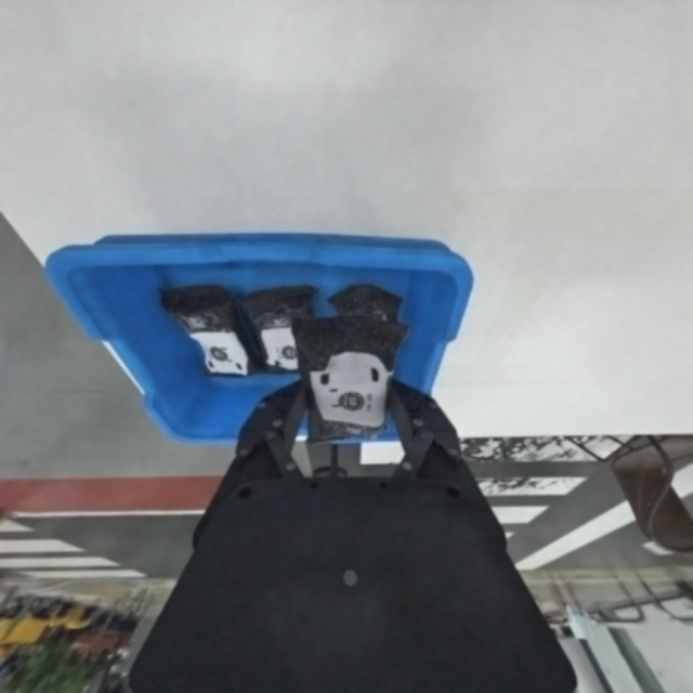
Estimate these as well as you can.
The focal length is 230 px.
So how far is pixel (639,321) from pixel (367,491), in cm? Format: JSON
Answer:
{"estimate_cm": 49.4}
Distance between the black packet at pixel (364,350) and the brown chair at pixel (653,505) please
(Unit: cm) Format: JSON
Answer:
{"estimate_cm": 178.6}
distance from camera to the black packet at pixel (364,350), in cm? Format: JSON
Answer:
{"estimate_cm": 15.4}
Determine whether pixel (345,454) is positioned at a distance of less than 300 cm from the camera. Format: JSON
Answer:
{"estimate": true}
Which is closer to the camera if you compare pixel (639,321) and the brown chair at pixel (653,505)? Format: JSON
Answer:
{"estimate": "pixel (639,321)"}
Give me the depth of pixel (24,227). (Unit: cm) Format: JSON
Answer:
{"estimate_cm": 24.9}
